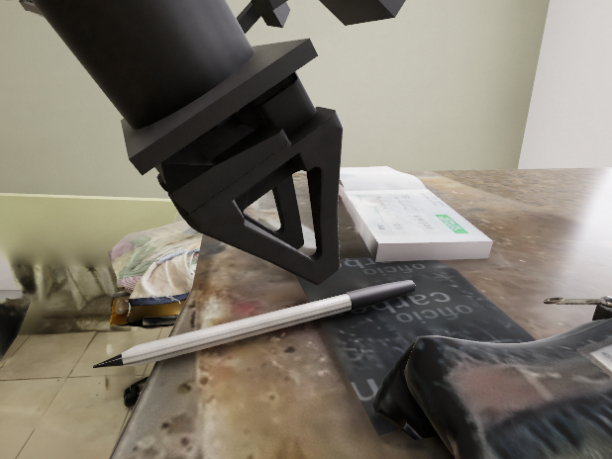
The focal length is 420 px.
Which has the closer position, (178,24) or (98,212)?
(178,24)

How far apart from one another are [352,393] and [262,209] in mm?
271

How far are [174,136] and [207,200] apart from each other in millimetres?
28

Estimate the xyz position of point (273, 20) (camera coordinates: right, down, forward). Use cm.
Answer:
(-3.7, -24.0, 47.7)

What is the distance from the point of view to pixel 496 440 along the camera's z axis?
130mm

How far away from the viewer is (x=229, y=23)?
14.6 centimetres

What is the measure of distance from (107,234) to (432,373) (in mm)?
1994

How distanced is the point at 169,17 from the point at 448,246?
0.25m

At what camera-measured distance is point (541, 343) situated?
0.18 m

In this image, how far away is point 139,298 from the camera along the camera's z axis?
48.37 inches

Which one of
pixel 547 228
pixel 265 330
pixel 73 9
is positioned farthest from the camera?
pixel 547 228

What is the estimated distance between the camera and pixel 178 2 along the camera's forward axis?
13.1 centimetres

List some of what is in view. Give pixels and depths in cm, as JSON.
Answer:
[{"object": "white pen", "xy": [164, 351], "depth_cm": 20.6}, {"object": "open white receipt book", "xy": [381, 217], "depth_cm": 37.1}]

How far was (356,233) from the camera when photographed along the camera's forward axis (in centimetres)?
37.0

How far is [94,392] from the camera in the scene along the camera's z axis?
173.3 cm

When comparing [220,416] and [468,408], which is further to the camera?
[220,416]

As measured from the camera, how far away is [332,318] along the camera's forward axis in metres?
0.24

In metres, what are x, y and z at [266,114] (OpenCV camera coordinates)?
(-0.014, -0.042, 0.151)
